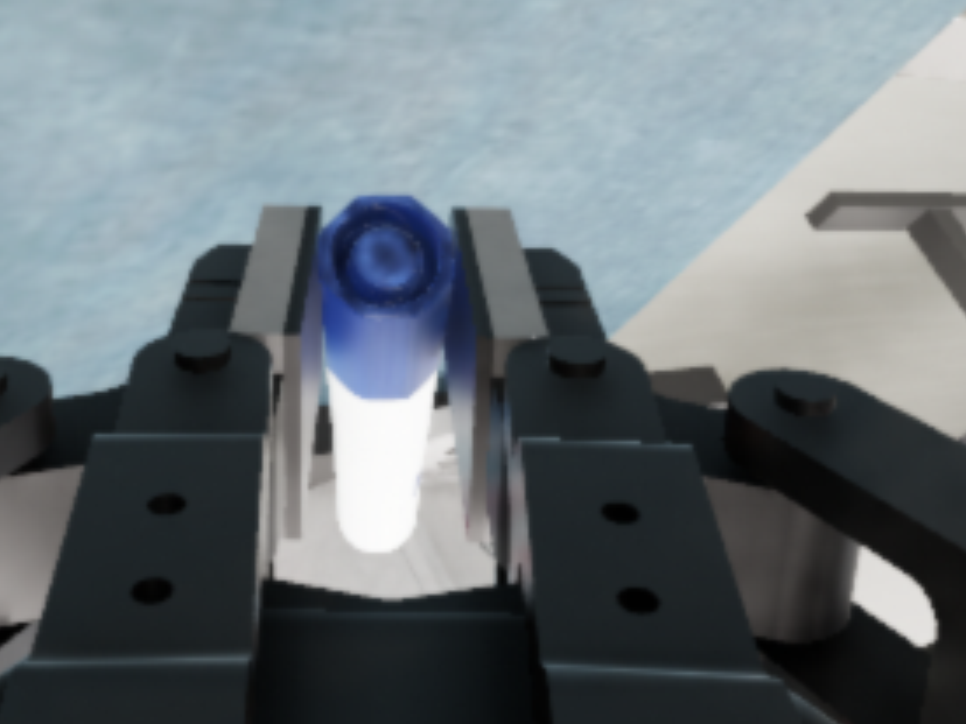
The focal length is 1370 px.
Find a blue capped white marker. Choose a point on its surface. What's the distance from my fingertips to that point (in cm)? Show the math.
Where the fingertips would meet: pixel (384, 307), depth ≈ 15.7 cm
Blue capped white marker: pixel (393, 487), depth ≈ 21.9 cm
Forward = object depth - fingertip depth = 21.9 - 15.7 = 6.2 cm
Right of the fingertips ≈ 0.3 cm
Down from the fingertips ≈ 3.4 cm
Straight-line distance = √(forward² + right² + down²) = √(6.2² + 0.3² + 3.4²) = 7.1 cm
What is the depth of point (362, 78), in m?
0.295
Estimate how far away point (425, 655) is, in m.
0.084
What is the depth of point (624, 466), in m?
0.093
